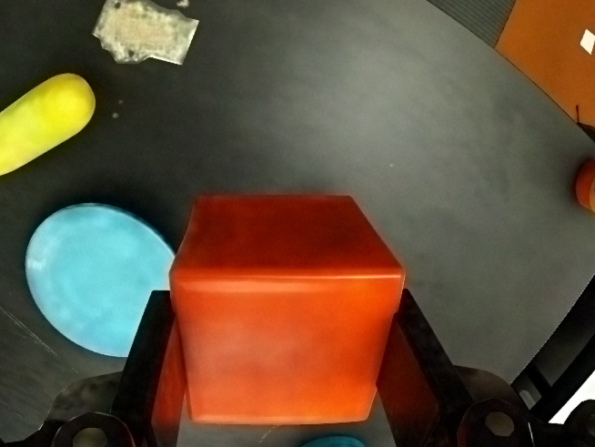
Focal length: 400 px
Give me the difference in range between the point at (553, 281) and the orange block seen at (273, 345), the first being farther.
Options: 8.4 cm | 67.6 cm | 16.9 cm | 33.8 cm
16.9 cm
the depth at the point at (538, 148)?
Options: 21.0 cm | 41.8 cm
21.0 cm
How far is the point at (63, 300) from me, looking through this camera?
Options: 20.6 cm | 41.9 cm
20.6 cm
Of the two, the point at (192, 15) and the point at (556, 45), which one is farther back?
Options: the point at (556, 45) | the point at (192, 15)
the point at (556, 45)
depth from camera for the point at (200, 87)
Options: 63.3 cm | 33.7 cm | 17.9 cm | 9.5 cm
17.9 cm
